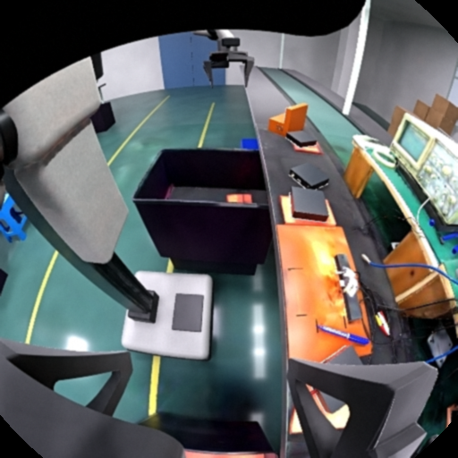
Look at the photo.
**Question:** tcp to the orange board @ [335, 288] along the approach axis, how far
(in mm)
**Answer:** About 332 mm.

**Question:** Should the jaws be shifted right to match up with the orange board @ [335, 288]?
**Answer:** yes

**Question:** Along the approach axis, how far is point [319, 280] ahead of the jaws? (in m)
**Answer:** 0.35 m in the pointing direction.

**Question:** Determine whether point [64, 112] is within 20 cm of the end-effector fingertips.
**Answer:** no

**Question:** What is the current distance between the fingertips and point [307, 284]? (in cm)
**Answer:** 39 cm.

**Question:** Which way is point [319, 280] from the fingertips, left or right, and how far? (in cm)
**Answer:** Estimate: 23 cm to the right.

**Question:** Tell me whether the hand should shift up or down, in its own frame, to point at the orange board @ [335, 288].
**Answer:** Move down.

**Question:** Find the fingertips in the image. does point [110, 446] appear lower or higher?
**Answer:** In the image, point [110, 446] appears lower than the fingertips.

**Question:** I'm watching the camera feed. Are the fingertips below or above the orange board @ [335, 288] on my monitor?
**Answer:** The fingertips appear below the orange board @ [335, 288] in the photo.

